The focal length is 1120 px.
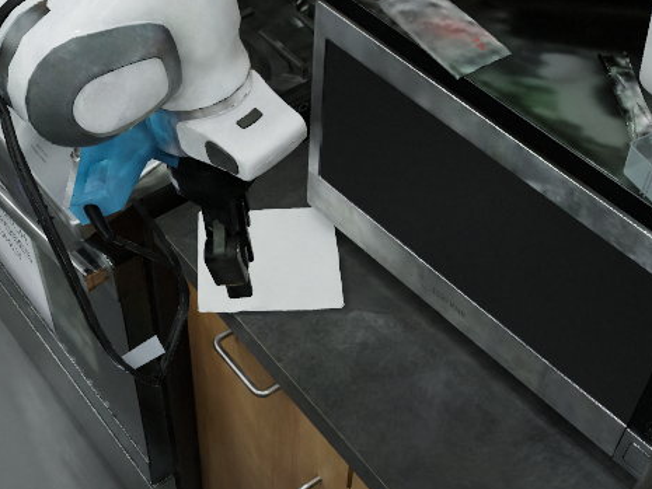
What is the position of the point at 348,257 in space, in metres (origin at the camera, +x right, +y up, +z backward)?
(0.025, -0.014, -1.271)

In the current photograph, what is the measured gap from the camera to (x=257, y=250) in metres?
1.268

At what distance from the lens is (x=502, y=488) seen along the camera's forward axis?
1.091 m

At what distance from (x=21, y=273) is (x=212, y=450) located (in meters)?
0.432

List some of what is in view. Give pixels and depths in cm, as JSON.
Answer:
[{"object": "flat rectangular packet", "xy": [414, 13], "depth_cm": 105.1}, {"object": "stove grate", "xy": [290, 84], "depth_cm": 132.8}]

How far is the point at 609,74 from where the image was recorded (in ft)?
3.307

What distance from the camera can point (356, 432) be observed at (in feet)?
3.688

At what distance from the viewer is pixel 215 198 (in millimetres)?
880

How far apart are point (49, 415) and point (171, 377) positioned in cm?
62.2

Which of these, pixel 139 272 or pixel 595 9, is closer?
pixel 595 9

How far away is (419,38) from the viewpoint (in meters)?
1.036

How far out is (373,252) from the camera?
4.050 ft

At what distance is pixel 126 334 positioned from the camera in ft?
4.688

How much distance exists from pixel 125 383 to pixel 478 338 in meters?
0.604

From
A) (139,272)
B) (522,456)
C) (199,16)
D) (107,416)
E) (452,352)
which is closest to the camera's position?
(199,16)

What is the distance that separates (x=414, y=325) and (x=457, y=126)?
28.4 cm

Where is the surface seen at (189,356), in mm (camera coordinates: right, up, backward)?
(-191, -157, -1563)

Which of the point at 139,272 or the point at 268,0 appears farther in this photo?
the point at 268,0
